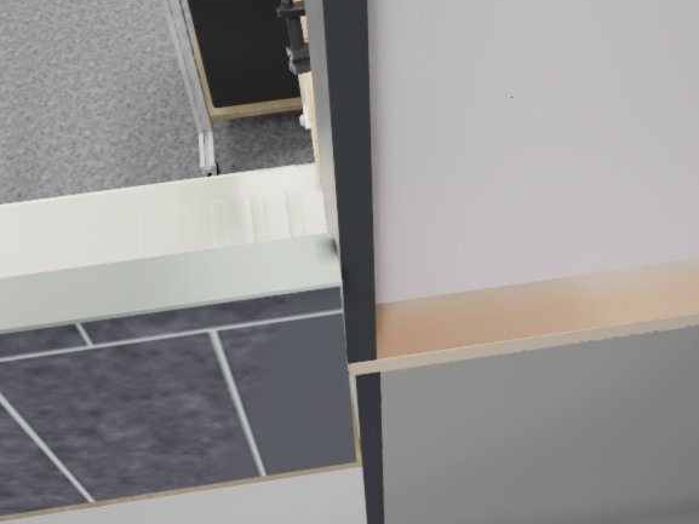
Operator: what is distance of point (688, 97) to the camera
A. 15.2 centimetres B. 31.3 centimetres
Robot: B. 31.3 centimetres
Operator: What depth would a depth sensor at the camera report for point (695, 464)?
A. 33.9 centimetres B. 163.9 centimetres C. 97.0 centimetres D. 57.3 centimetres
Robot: D. 57.3 centimetres
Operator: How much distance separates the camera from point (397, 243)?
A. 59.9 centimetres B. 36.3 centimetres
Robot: B. 36.3 centimetres
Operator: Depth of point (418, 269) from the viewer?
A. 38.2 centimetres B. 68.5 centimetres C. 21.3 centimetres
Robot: A. 38.2 centimetres
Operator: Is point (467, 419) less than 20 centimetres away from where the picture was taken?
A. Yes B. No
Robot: B. No
